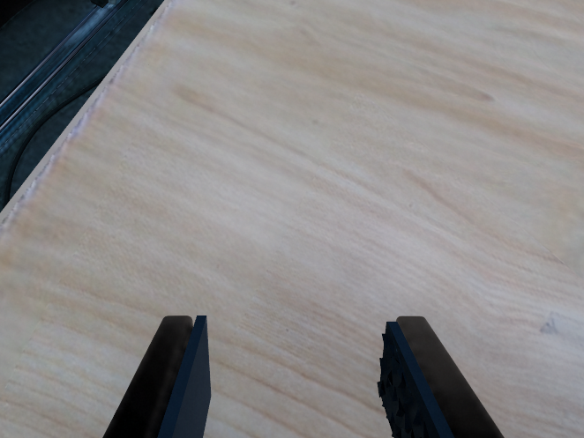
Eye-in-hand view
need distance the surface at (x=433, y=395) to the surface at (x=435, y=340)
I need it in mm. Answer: 15
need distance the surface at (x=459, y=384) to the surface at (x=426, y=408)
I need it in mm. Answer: 8
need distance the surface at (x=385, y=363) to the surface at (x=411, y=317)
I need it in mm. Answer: 11
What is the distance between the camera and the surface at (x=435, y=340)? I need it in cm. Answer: 8.2
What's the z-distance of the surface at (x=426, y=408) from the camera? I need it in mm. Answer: 67
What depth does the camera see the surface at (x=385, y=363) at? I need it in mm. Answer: 90
